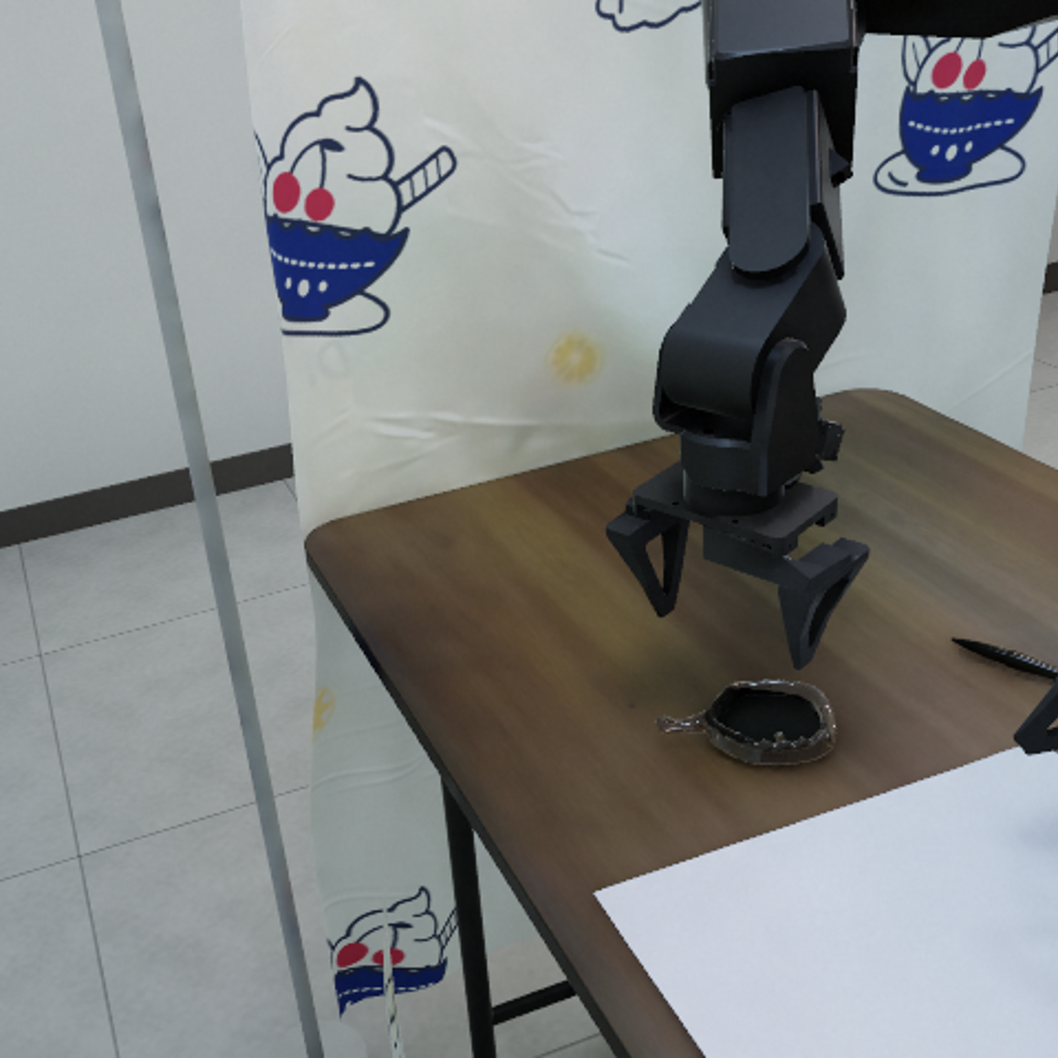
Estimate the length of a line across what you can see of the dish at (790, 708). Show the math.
Actual span ≈ 10.7 cm
Edges: (654, 721), (834, 721)
Apparent span = 834 - 654 = 180 px
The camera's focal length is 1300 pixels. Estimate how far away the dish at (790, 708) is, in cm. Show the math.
Depth = focal length * actual span / apparent span = 1300 * 10.7 / 180 = 77.3 cm
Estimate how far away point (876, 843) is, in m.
0.717
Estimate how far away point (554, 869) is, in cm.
72.9
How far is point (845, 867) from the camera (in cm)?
70.3
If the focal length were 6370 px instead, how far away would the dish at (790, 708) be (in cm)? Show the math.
Depth = focal length * actual span / apparent span = 6370 * 10.7 / 180 = 378.7 cm
